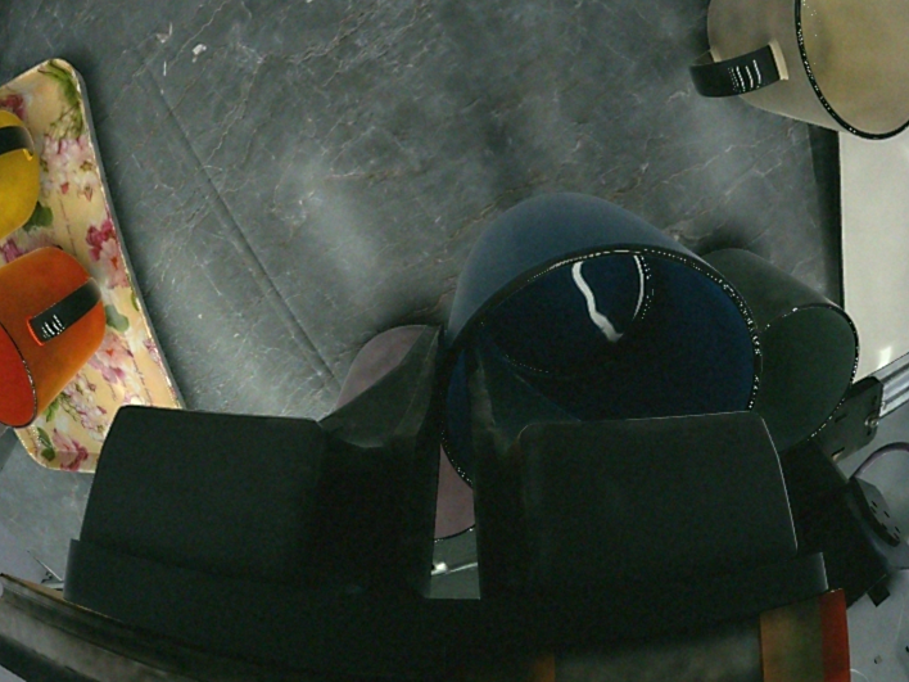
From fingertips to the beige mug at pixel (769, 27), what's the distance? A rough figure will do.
7 inches.
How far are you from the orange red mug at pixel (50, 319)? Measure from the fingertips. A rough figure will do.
8 inches.
